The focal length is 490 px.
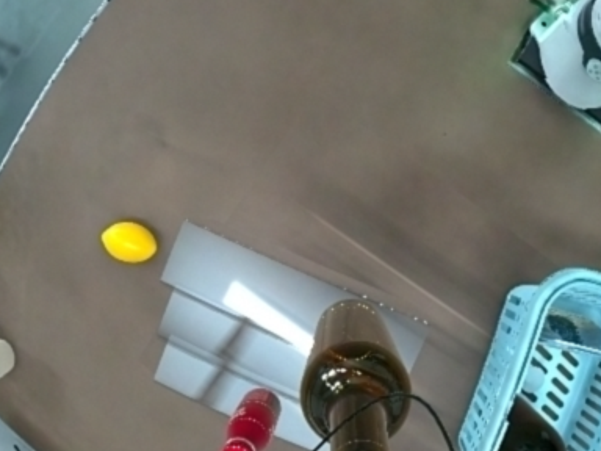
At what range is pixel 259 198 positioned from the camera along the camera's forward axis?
661mm

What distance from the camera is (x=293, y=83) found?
2.159 feet

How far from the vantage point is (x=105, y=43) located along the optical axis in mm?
687

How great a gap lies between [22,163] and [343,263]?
528mm

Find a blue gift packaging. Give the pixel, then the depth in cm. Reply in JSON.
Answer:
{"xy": [592, 343], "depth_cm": 53.9}

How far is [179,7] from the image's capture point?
26.60 inches

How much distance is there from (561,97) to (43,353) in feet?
2.85

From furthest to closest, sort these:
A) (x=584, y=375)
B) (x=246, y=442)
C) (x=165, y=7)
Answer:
(x=165, y=7) → (x=584, y=375) → (x=246, y=442)

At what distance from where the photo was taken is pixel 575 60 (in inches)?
20.93

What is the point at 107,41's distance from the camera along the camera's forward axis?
68.6cm

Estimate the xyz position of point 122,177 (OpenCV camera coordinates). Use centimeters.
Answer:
(-25.9, -6.8, 68.0)

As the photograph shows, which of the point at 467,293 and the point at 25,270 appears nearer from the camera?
the point at 467,293

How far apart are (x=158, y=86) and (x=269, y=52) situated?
16.9 cm

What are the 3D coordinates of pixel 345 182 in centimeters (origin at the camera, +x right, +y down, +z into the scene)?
(5.9, -5.7, 65.0)

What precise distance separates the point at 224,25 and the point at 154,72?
12.4cm

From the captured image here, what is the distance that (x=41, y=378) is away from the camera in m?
0.69

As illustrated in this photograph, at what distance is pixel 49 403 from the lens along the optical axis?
0.69 meters

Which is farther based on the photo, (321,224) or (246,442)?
(321,224)
